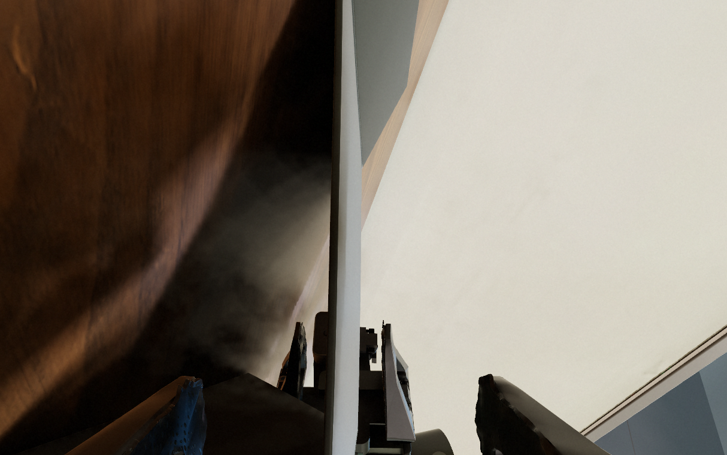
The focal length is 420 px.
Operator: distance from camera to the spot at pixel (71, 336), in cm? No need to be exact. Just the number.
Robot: 10
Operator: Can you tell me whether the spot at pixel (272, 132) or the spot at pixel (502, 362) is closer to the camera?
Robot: spot at pixel (272, 132)
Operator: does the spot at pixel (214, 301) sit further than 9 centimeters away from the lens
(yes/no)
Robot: yes
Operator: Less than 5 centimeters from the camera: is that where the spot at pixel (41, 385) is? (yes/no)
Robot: no
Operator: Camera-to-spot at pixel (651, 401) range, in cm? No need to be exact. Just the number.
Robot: 47
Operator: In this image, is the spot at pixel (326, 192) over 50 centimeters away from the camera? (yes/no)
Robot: no
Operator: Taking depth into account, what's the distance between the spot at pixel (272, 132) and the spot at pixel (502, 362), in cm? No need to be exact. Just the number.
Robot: 48
